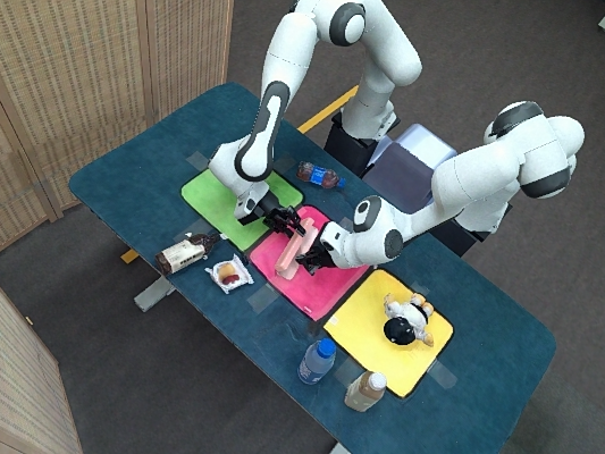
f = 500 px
**Who is nearer to the camera, the plastic drink bottle at column 324, row 179 or the white packaged snack at column 229, row 278?
1) the plastic drink bottle
2) the white packaged snack**
2) the white packaged snack

**Of the pale pink pencil case at column 288, row 265 and the beige bottle at column 354, row 400, which lies nearer to the camera?
1) the beige bottle
2) the pale pink pencil case**
1) the beige bottle

**Is point column 336, row 157 or the dark brown bottle at column 183, row 254 the nearer one?
1) the dark brown bottle at column 183, row 254
2) point column 336, row 157**
1) the dark brown bottle at column 183, row 254

**I need to know: is the blue bottle at column 310, row 363 over 200 cm from the camera?
1) Yes
2) No**
2) No

**Point column 218, row 65 closer than point column 1, row 42?
1) Yes
2) No**
2) No

